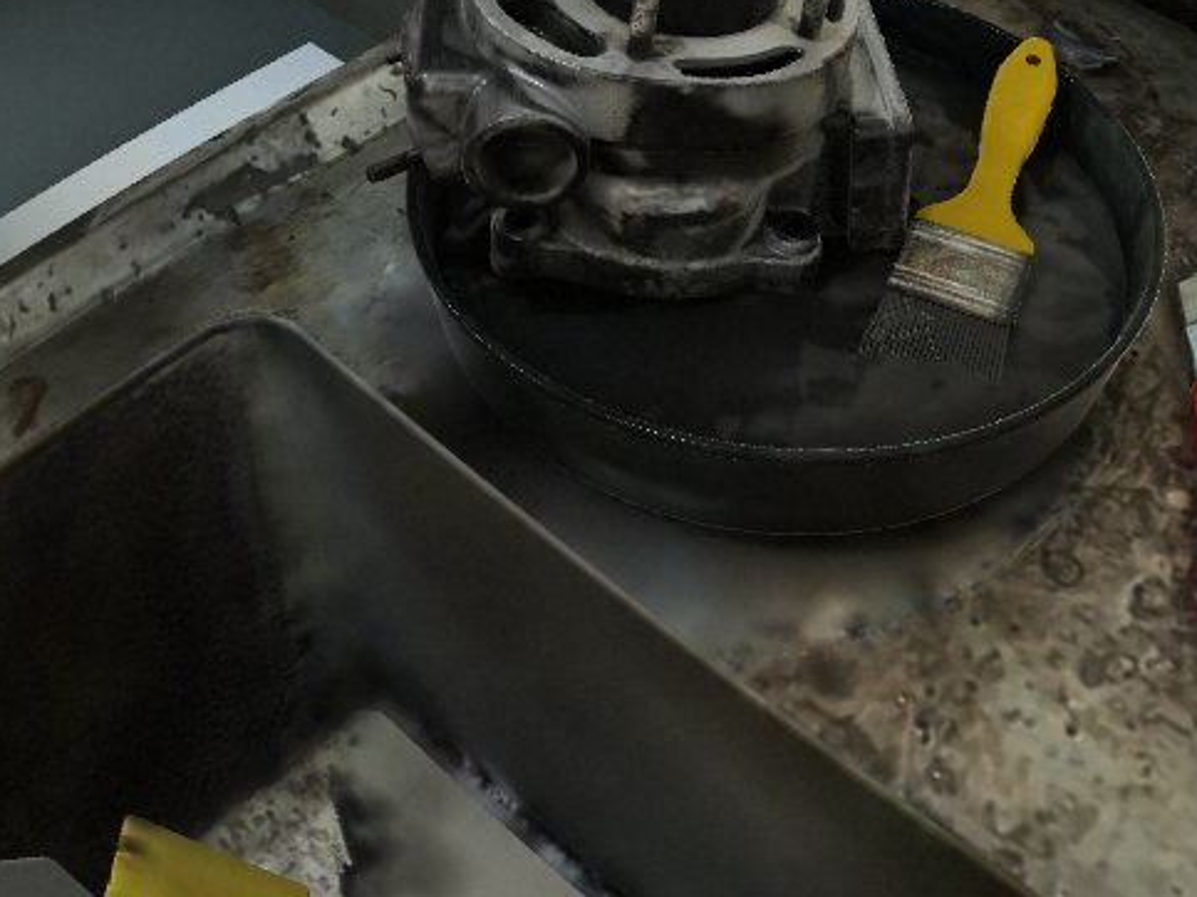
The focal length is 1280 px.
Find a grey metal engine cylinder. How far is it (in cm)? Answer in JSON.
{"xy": [717, 157], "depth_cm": 40.1}
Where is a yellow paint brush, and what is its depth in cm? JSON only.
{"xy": [972, 236], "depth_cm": 45.5}
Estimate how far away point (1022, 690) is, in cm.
36.8
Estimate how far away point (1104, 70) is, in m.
0.604
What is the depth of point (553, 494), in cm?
40.8
